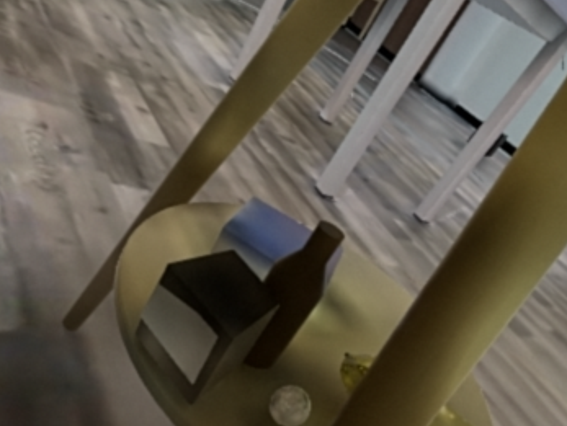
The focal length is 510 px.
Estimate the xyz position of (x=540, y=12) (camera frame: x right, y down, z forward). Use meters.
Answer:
(0.718, -0.539, 1.491)

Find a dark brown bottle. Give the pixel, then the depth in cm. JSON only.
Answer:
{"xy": [298, 292], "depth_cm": 33.2}

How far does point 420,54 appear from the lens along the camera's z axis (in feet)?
4.502

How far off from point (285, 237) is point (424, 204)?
143.7 centimetres

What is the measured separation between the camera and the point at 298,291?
1.089 feet

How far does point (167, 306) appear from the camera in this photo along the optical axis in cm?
31.0

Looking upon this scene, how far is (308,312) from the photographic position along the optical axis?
1.132 feet

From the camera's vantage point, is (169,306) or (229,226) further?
(229,226)

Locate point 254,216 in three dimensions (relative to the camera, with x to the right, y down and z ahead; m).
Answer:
(-0.027, 0.008, 0.497)

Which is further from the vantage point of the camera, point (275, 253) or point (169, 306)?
point (275, 253)

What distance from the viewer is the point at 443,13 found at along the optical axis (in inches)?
52.09

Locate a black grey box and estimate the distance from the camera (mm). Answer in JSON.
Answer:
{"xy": [209, 328], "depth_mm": 289}

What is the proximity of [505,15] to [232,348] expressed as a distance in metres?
1.786

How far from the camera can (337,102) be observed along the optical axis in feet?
7.594

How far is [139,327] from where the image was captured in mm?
329

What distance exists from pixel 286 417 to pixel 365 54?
2089 millimetres

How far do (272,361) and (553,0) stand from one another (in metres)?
1.428

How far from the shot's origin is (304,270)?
13.13 inches

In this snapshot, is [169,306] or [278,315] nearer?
[169,306]
